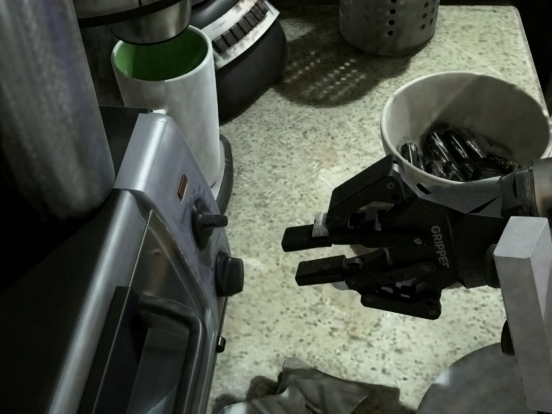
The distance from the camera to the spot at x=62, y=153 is 40.9 cm.
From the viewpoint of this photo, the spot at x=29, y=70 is 36.4 cm away.
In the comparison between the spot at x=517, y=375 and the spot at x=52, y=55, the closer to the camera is the spot at x=52, y=55.
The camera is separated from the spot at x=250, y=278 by 68.1 cm.
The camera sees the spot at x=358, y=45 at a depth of 89.2 cm.
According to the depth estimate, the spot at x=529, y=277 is 41.2 cm from the camera.
